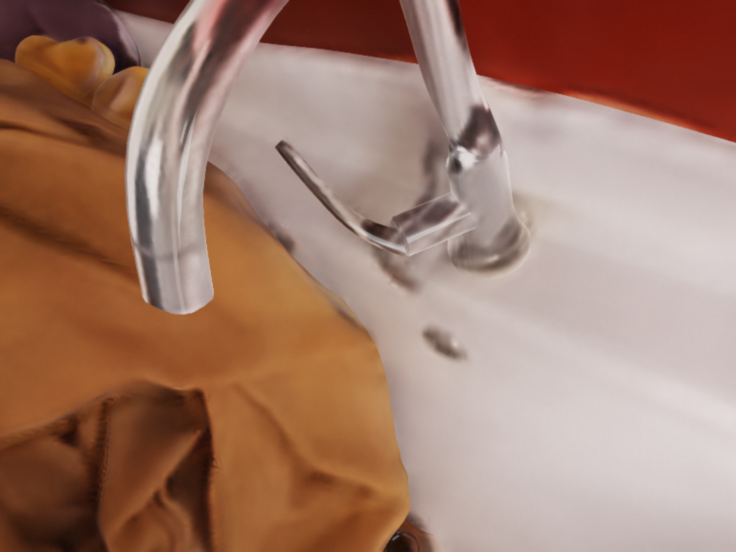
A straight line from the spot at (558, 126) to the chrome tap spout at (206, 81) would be 0.223 meters long.
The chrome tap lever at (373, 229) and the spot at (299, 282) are 0.080 meters apart.
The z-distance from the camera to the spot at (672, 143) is 0.308 meters.
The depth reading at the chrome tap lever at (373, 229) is 0.328 meters.
